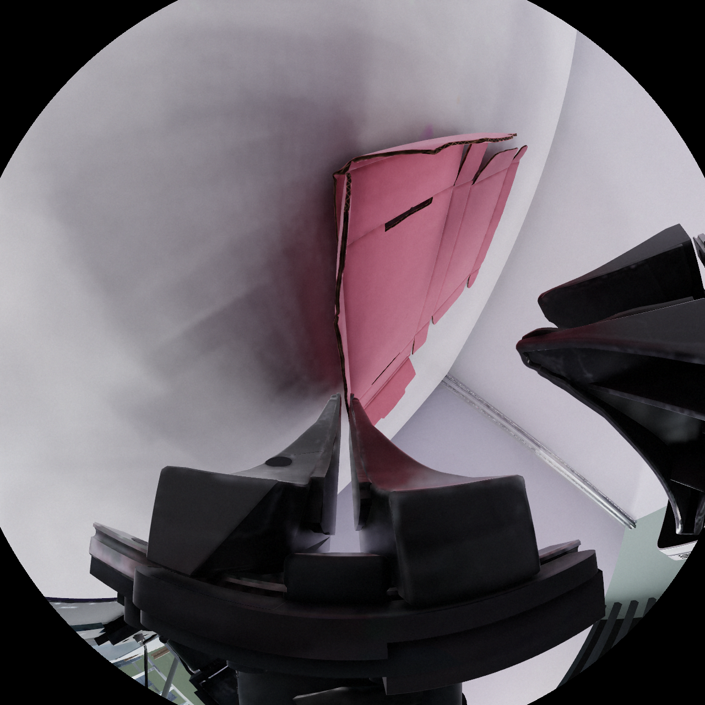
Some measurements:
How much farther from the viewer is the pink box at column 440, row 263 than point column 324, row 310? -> roughly 0.055 m
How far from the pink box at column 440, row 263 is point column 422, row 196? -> roughly 0.069 m
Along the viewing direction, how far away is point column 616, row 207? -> roughly 0.263 m
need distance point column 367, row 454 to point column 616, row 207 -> roughly 0.571 m
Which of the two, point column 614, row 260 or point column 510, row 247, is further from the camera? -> point column 510, row 247
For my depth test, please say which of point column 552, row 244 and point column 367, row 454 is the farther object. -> point column 552, row 244
